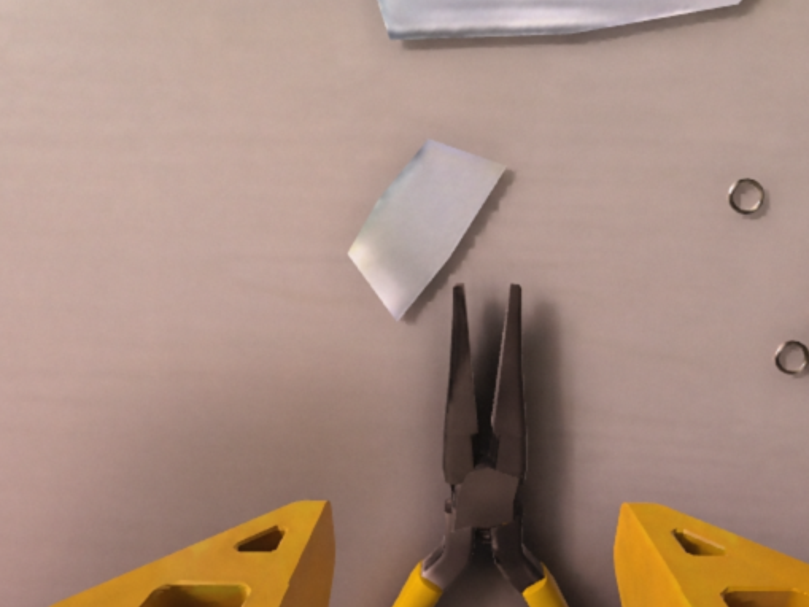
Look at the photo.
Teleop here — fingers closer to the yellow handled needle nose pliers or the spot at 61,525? The yellow handled needle nose pliers
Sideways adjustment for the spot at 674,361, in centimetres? Right by 5 centimeters
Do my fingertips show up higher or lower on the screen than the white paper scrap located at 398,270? Lower
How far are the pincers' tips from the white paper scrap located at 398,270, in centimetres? About 6 centimeters
